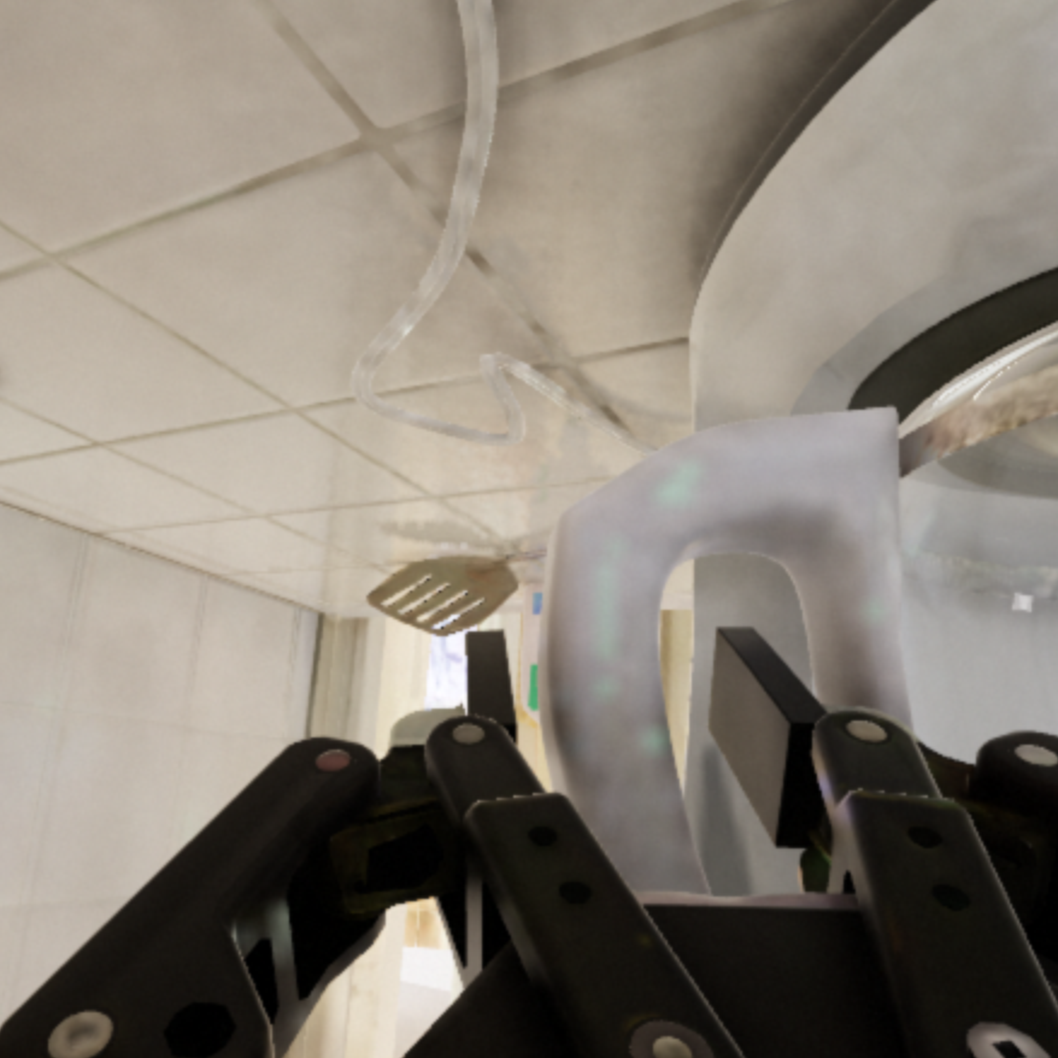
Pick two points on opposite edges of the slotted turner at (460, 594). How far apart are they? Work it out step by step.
True size ≈ 9.5 cm
Endpoints: (366, 600), (515, 591)
Size in the image = √((515 - 366)² + (600 - 591)²) = 149 px
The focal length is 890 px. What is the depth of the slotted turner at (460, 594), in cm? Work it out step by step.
Depth = focal length × true size / size in the image = 890 × 9.5 / 149 = 56.7 cm
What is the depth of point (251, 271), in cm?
25.4
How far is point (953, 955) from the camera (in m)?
0.076
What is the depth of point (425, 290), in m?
0.211
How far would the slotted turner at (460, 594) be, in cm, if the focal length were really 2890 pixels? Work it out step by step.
Depth = focal length × true size / size in the image = 2890 × 9.5 / 149 = 184.3 cm
